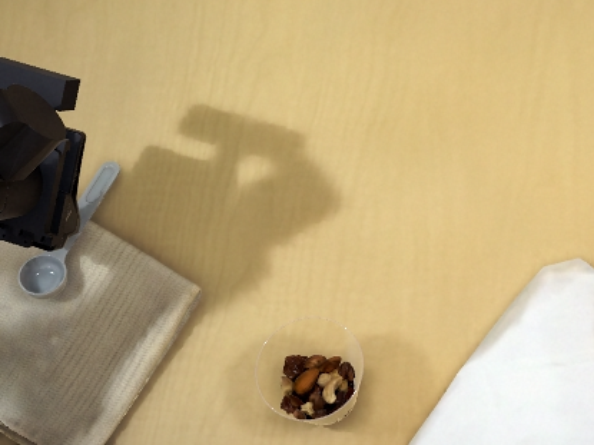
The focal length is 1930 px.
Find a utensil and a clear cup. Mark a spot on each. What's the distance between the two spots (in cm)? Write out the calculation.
Utensil: at (36, 278), depth ≈ 167.7 cm
Clear cup: at (319, 335), depth ≈ 159.2 cm
Offset across the image ≈ 25.5 cm
Depth offset = 167.7 - 159.2 = 8.5 cm
Total distance = sqrt(offset across the image^2 + depth offset^2) = sqrt(25.5^2 + 8.5^2) = 26.9 cm
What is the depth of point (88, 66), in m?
1.78
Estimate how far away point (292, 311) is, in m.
1.65
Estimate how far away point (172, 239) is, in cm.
169.4
